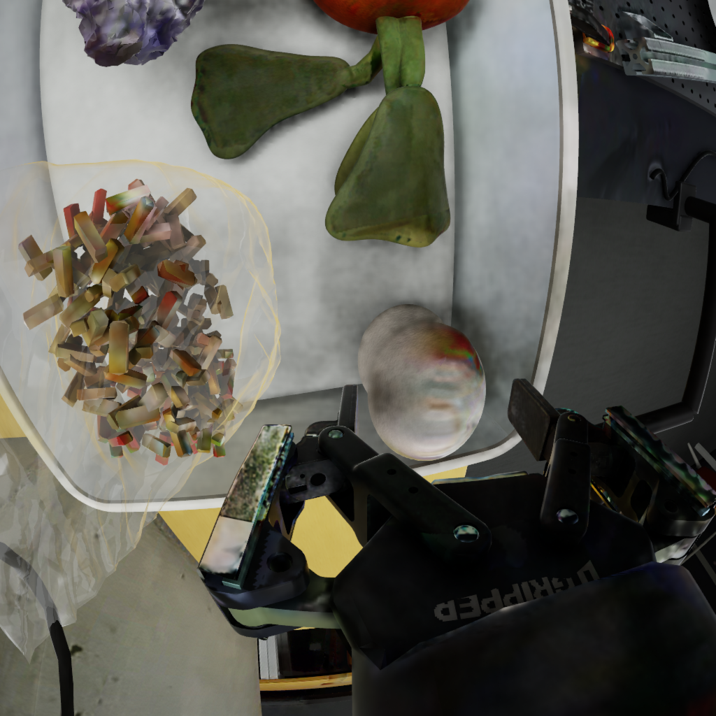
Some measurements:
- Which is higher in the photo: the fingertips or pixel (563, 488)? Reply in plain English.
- In the photo, the fingertips appear higher than pixel (563, 488).
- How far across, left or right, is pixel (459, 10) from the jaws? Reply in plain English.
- 1.1 cm right to line up with pixel (459, 10).
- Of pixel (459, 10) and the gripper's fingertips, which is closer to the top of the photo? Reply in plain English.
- Pixel (459, 10) is closer to the top edge than the gripper's fingertips.
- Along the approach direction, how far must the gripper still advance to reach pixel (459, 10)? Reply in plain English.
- Roughly 0.7 cm.
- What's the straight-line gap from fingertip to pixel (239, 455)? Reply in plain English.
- It measures 12.7 cm.
